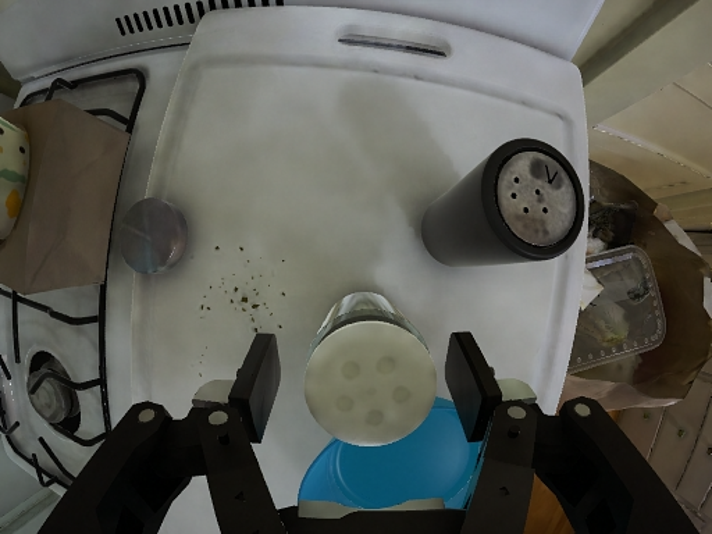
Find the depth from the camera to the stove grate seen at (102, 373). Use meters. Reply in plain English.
It's 0.221 m away.
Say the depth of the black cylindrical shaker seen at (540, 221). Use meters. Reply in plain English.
That's 0.087 m.
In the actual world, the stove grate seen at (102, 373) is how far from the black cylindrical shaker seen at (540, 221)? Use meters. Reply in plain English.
0.324 m or so.
